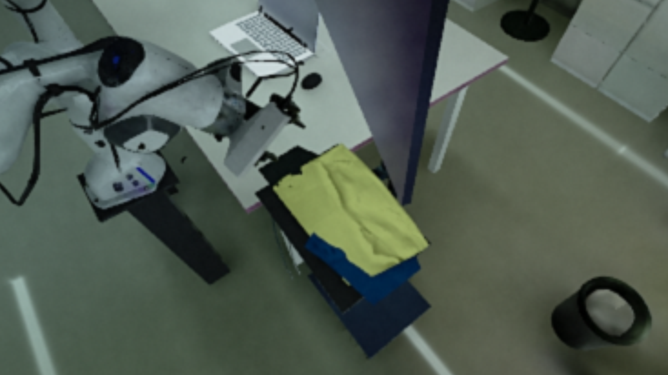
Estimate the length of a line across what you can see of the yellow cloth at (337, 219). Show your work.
Physical size ≈ 25.5 cm
Endpoints: (304, 247), (383, 183)
Size in pixels = √((383 - 304)² + (247 - 183)²) = 102 px
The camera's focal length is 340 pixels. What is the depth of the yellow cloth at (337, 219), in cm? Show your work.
Distance = focal length × physical size / size in pixels = 340 × 25.5 / 102 = 85.0 cm
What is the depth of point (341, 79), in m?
1.309
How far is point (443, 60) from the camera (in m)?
1.382
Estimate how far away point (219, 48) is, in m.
1.380
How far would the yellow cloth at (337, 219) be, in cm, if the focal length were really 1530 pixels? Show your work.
Distance = focal length × physical size / size in pixels = 1530 × 25.5 / 102 = 382.5 cm
